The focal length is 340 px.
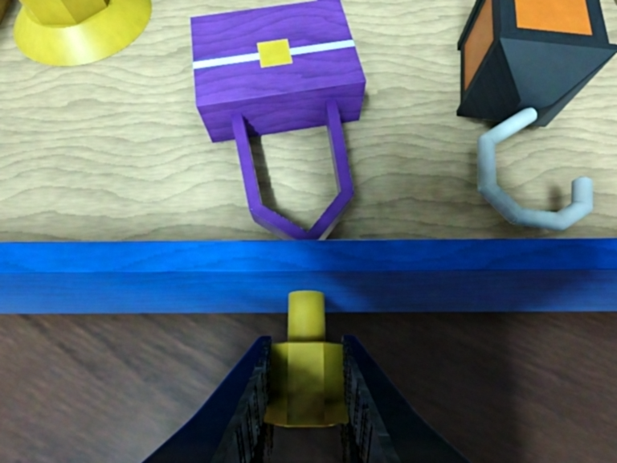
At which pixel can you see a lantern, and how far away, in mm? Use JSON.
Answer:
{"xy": [516, 77], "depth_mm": 105}

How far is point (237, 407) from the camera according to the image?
5.1cm

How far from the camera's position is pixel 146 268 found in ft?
0.214

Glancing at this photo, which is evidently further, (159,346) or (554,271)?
(159,346)

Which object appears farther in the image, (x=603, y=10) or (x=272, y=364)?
(x=603, y=10)

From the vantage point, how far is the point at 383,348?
0.369ft

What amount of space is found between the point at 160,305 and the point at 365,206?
0.240 feet

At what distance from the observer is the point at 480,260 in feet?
0.214

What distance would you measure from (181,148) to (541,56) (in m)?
0.124

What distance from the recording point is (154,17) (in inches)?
6.19

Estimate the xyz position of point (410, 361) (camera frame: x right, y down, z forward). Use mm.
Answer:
(33, 43, 111)

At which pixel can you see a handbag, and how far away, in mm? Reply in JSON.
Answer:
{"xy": [256, 51], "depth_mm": 120}

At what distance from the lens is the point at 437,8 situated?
157mm

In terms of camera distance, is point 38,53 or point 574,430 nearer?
point 574,430

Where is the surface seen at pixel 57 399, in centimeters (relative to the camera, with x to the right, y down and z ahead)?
(-8.1, 5.4, 10.8)

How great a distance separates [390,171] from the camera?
0.406ft

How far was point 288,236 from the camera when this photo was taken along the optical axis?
10.2 cm

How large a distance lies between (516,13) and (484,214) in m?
0.064
